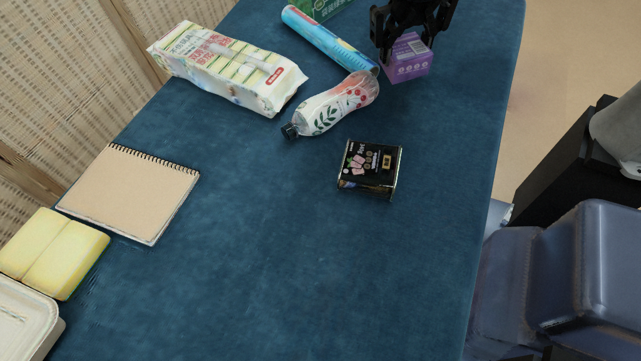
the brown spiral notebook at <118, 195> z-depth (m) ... 0.591
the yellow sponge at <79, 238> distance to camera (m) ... 0.531
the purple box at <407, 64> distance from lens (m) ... 0.558
